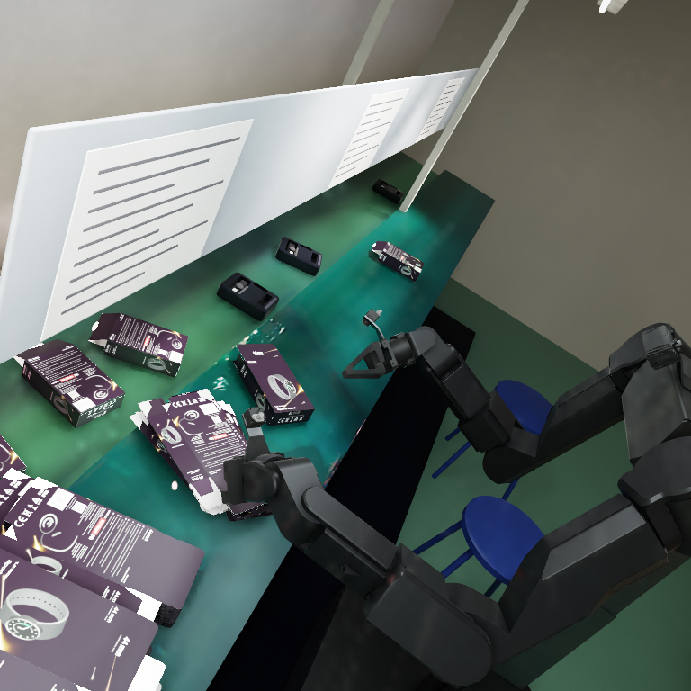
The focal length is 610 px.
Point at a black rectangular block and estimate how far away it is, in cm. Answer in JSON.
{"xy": [238, 290], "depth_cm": 161.2}
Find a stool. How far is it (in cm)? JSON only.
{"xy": [508, 542], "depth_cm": 177.4}
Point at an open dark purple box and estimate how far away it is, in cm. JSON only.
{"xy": [266, 390], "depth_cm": 125.7}
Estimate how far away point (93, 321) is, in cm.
131.1
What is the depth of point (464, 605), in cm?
81.2
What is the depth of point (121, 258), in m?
0.657
